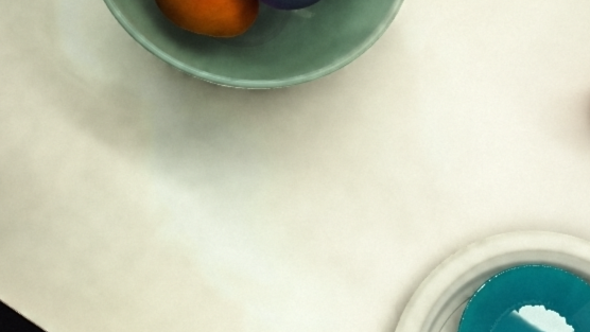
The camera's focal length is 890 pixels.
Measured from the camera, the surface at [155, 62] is 52 cm away.
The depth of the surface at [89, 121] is 51 cm.
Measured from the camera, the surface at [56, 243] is 49 cm away.
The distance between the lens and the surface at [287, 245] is 50 cm.
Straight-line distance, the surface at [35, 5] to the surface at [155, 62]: 8 cm.
